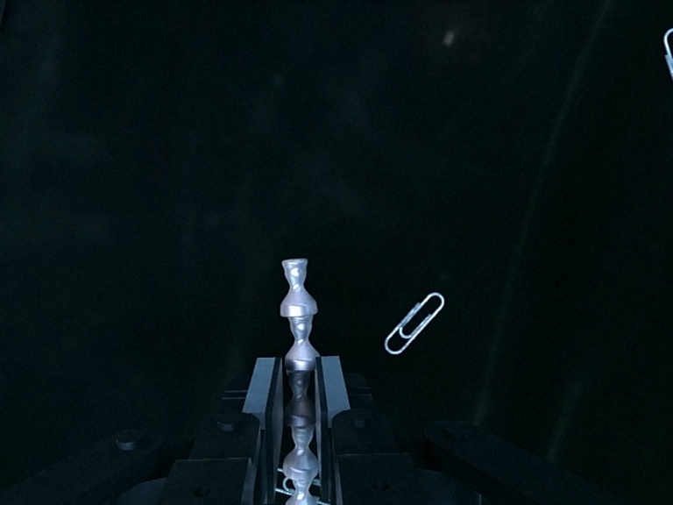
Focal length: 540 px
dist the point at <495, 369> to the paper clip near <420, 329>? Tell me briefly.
About 3.2 cm apart.
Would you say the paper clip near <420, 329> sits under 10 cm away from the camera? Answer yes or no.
No
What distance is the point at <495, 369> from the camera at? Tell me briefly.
Depth: 19.3 cm.
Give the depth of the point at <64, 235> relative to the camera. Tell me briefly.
Estimated at 17.7 cm.
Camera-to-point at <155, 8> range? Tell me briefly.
16.6 cm.
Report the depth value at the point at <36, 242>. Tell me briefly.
Close to 17.6 cm.
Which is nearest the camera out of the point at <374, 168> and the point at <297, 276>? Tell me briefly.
Looks like the point at <297, 276>.
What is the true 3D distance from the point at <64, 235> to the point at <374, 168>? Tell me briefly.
Approximately 10.5 cm.
